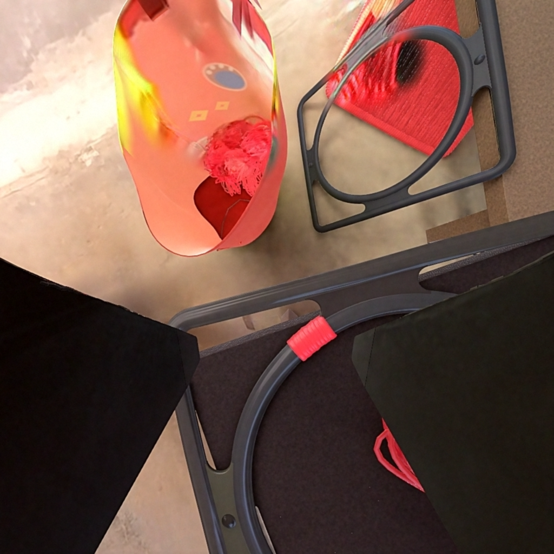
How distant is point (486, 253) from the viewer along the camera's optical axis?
0.544ft

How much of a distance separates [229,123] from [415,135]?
1.346 feet

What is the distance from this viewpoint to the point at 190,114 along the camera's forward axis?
35.2 cm

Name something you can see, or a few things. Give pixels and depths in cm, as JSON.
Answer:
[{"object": "red twine", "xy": [218, 172], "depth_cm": 41.2}]

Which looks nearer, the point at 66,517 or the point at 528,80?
the point at 66,517

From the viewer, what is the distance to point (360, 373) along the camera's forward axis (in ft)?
0.26

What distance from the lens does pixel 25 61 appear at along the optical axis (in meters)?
0.58

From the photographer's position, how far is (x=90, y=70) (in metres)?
0.57

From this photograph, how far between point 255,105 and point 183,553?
1036mm

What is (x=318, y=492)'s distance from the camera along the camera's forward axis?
6.18 inches

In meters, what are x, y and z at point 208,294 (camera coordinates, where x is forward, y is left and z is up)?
(0.521, 0.171, -0.043)

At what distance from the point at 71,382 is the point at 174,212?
12.66 inches

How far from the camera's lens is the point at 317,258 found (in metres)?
0.50

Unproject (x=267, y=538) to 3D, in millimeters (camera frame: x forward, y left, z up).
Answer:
(160, 7, -201)

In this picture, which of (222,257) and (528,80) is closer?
(528,80)

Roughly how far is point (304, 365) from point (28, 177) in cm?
86.3

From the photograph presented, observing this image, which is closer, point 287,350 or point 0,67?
point 287,350

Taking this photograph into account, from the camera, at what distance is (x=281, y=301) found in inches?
6.06
